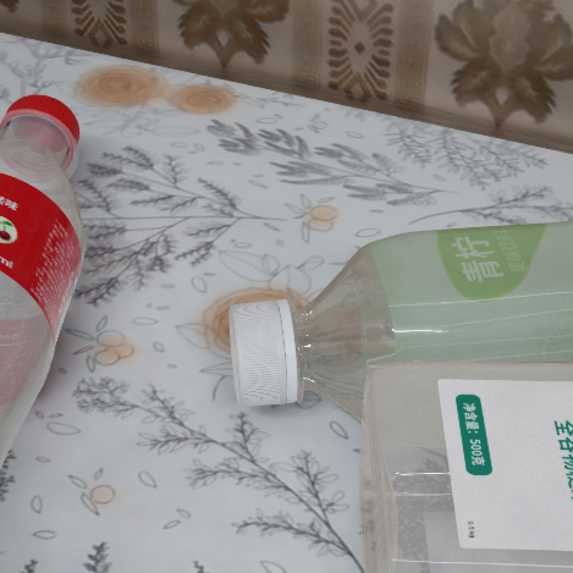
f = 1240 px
<question>Estimate the real-world distance between the spot at (280, 467) and the spot at (312, 546).
(A) 3.3 centimeters
(B) 5.0 centimeters
(C) 7.6 centimeters</question>
<answer>A</answer>
<question>Any idea how far the spot at (243, 273) is from the spot at (192, 136)?
(A) 9.9 centimeters
(B) 15.0 centimeters
(C) 6.6 centimeters</question>
<answer>A</answer>
<question>distance from the spot at (374, 177) to the spot at (373, 73)?
(A) 9.6 centimeters
(B) 15.0 centimeters</question>
<answer>A</answer>
<question>Is it the case that the spot at (373, 73) is closer to the camera than the spot at (280, 467)?
(A) Yes
(B) No</question>
<answer>B</answer>
<question>Please report the distance between the lens and the spot at (374, 177).
(A) 51.1 centimeters
(B) 91.9 centimeters</question>
<answer>A</answer>
